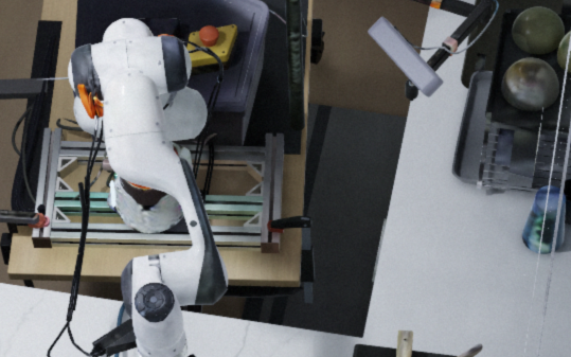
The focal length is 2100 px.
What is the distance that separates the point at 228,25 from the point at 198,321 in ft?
2.229

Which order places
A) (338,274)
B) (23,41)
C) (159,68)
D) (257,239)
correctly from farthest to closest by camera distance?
(23,41)
(338,274)
(257,239)
(159,68)

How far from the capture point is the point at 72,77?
3.748m

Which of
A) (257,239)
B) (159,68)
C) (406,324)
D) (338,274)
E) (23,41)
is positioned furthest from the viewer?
(23,41)

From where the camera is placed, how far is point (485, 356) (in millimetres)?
3981

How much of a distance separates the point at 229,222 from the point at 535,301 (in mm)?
710

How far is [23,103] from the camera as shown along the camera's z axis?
18.067 feet

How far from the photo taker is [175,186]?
3662 millimetres

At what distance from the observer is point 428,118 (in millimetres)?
4311

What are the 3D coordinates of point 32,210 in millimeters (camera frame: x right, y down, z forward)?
(-529, 67, 4399)

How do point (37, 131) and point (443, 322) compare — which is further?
point (37, 131)

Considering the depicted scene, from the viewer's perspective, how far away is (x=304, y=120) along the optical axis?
177.42 inches

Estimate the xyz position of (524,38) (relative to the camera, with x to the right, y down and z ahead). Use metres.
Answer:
(0.467, -0.273, 4.093)

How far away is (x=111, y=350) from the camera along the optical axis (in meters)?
3.732

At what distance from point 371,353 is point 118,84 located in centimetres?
64.1

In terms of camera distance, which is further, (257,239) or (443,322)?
(257,239)

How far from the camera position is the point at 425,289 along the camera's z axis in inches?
160.26

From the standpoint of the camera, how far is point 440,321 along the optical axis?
402.8cm

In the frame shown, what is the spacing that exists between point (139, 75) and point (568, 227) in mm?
984

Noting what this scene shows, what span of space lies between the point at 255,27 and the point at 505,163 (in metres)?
0.629

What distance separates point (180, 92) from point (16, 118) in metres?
1.523

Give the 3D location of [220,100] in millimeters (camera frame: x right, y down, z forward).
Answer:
(-133, -162, 4335)

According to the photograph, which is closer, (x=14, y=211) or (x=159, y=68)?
(x=159, y=68)
